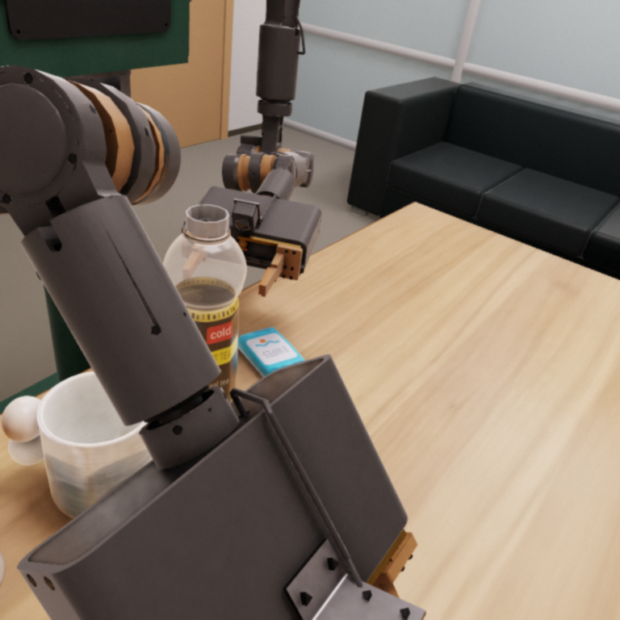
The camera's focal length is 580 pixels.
How much more depth does the spot at pixel <108, 43> have than the spot at pixel <29, 132>?
Answer:
Just about 544 millimeters.
Report the depth value at the spot at pixel <219, 467>.
Answer:
Close to 206 millimeters.
Estimate how far from the lens the spot at pixel <166, 135> is.
Answer:
Depth: 279 millimeters.
In this picture, how far from the camera is the spot at pixel <159, 371>?
Answer:
Approximately 206 millimeters.
Guess how far the spot at pixel <90, 177> is from the lens.
Answer:
Depth: 206 millimeters.
What's the z-distance of the spot at pixel <43, 237> from the camera?
Answer:
I'd say 200 millimeters.
